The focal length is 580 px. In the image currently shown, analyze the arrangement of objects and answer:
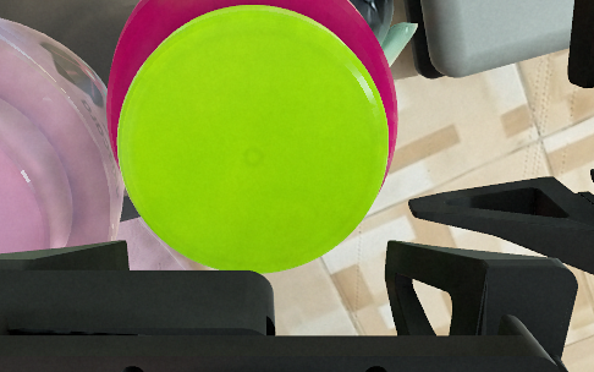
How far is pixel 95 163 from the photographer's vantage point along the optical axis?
0.713 ft

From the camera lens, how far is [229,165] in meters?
0.18

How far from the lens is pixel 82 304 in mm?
108

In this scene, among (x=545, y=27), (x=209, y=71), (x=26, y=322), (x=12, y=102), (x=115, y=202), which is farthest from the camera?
(x=545, y=27)

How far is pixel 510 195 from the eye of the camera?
26.7 centimetres

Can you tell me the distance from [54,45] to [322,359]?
0.724 feet

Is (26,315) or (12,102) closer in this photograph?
(26,315)

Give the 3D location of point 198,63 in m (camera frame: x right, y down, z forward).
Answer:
(-0.029, -0.036, 0.171)

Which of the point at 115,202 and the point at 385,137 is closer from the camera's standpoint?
the point at 385,137

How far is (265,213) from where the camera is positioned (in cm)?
18.9

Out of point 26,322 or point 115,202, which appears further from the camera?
point 115,202

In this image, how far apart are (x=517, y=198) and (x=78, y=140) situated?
0.630 feet

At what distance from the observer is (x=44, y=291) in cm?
11.0

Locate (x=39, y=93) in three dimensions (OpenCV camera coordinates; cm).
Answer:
(-9.3, -3.3, 20.5)

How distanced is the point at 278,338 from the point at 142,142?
100mm

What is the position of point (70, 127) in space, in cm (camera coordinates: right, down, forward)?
(-8.4, -2.2, 21.0)

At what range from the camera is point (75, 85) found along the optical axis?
23.6 centimetres

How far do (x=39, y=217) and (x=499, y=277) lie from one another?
143 mm

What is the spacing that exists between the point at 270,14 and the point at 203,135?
41 millimetres

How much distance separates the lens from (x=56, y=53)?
0.25 m

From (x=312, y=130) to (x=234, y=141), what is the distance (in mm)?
25

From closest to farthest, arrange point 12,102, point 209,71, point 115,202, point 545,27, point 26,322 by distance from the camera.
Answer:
point 26,322 < point 209,71 < point 12,102 < point 115,202 < point 545,27

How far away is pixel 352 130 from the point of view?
0.18 metres
